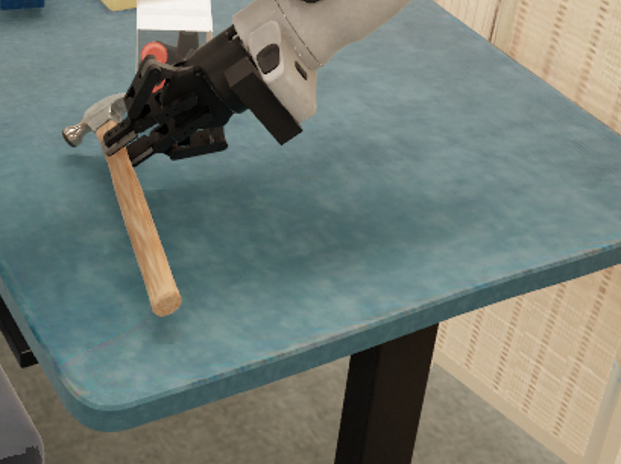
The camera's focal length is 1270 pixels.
- how far away is the hammer at <151, 270> from the camera in this shot
[m] A rough figure will do.
- 1.1 m
- Out of the spot at <116, 108> and the spot at <2, 0>, which one is the farther away?
- the spot at <2, 0>
- The spot at <211, 103> — depth (m)? A rough figure will do.
- 1.2 m
- the depth at the spot at <220, 40> (m)? A rough figure will do.
- 1.2 m
- Is the spot at <216, 149> in excess of 2 m from the lens? Return a boolean.
- false
- distance from camera to the spot at <148, 235> (m)? A rough figure will do.
- 1.1 m
- depth from camera for the spot at <346, 432>
[m] A rough figure will do.
- 1.5 m
